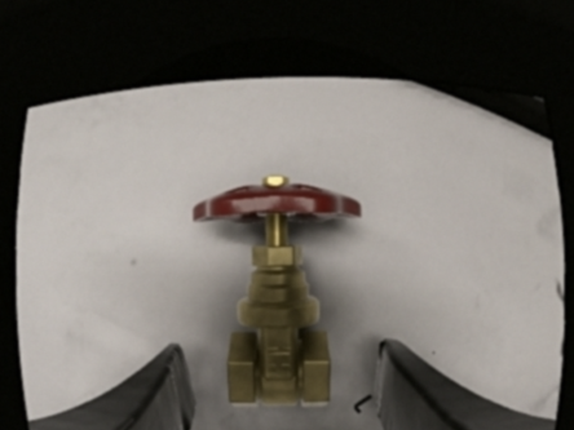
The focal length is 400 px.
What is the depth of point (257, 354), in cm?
12.0
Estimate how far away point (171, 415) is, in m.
0.10
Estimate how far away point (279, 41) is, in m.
0.02
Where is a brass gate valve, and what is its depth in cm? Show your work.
Location: (276, 307)
Endpoints: (277, 175), (277, 405)
Apparent size = 405 - 175 = 230 px
Physical size: about 7.1 cm
Distance = focal length * physical size / apparent size = 400 * 7.1 / 230 = 12.3 cm
